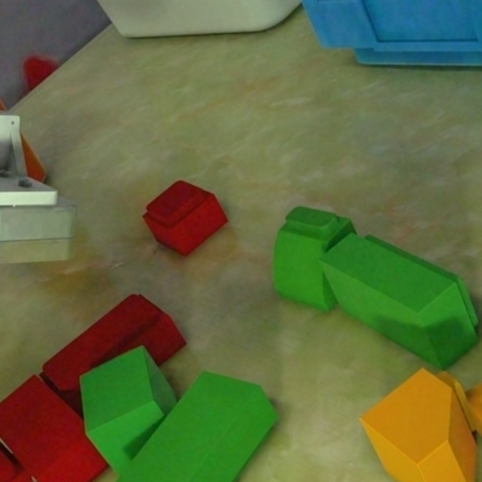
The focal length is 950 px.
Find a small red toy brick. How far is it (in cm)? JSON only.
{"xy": [181, 218], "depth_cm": 50.3}
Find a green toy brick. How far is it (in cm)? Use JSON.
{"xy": [214, 448], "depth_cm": 36.0}
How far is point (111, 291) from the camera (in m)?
0.521
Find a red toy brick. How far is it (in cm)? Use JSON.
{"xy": [61, 460], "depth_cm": 39.9}
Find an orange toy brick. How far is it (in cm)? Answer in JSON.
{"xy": [414, 451], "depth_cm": 30.4}
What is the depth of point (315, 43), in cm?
62.6
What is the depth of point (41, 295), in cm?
55.3
